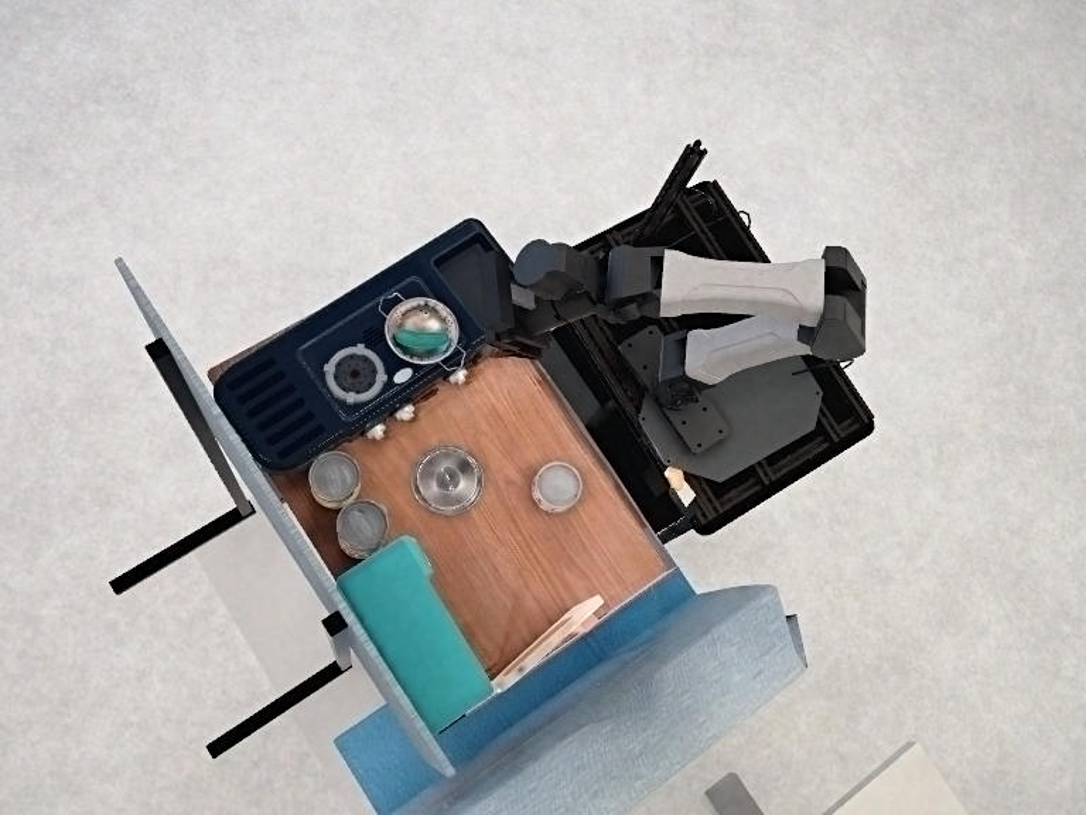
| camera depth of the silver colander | 5 ft |
